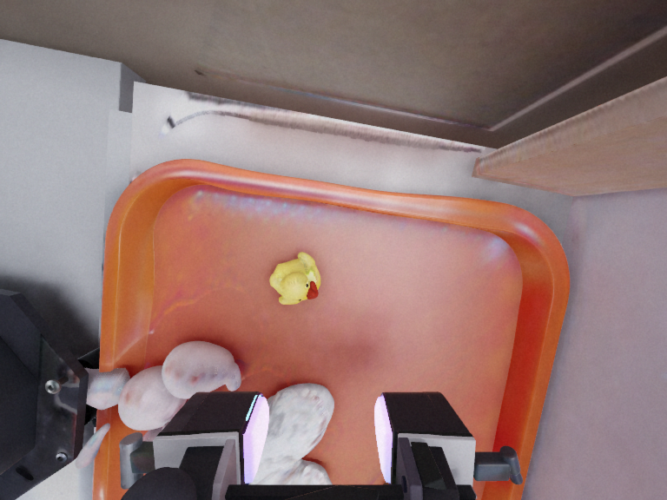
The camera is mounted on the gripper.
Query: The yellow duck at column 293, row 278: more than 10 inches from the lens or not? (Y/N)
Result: N
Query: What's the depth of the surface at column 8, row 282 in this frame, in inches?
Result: 7.5 inches
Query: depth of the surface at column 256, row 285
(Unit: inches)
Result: 7.1 inches
